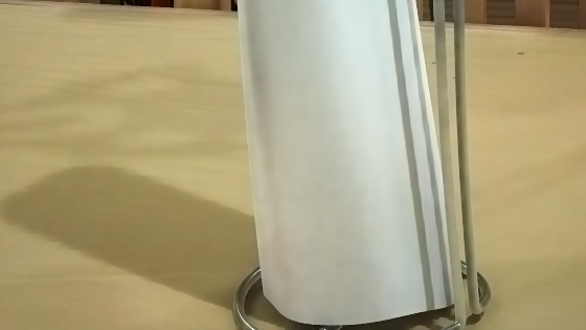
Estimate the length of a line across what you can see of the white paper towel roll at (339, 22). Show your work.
True size ≈ 8.5 cm
Edges: (239, 33), (417, 15)
Size in pixels = √((417 - 239)² + (33 - 15)²) = 179 px
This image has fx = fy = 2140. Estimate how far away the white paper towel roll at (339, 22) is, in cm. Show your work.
Distance = focal length × true size / size in pixels = 2140 × 8.5 / 179 = 101.6 cm
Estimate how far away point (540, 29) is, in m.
1.454
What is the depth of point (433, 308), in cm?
104.5
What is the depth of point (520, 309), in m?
1.058
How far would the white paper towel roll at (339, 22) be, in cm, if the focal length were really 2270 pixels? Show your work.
Distance = focal length × true size / size in pixels = 2270 × 8.5 / 179 = 107.8 cm
